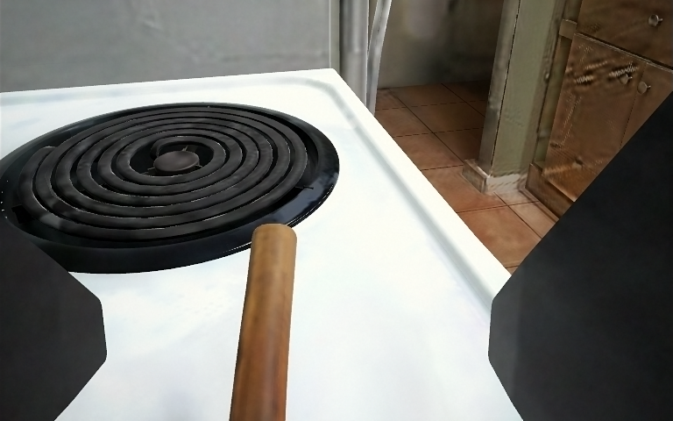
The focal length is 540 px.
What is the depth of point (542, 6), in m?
1.790
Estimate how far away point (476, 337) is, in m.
0.247
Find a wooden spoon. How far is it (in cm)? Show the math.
Position in the image: (259, 313)
Endpoints: (241, 321), (290, 324)
Apparent size = sqrt((290 - 241)^2 + (324 - 321)^2) = 49 px
True size ≈ 1.4 cm
Depth = focal length * true size / apparent size = 540 * 1.4 / 49 = 15.4 cm
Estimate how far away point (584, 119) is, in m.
1.761
